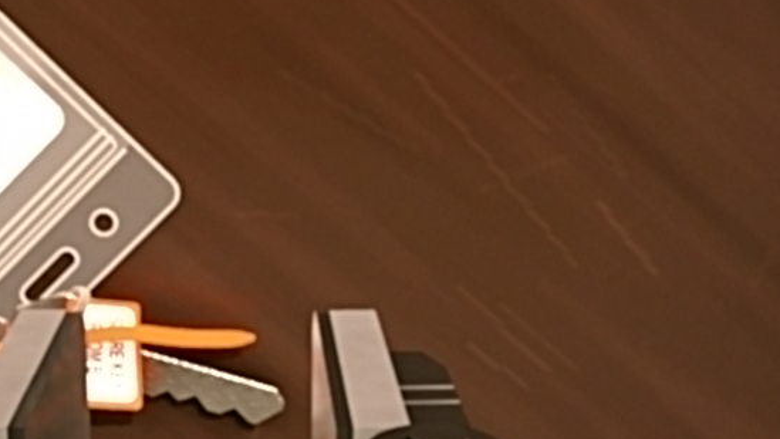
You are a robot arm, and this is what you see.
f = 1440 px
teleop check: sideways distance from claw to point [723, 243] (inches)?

3.8 in to the right.

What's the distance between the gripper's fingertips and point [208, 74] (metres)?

About 0.124 m.

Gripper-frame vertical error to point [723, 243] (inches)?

0.6 in down.

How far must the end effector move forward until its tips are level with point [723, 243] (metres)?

About 0.123 m.

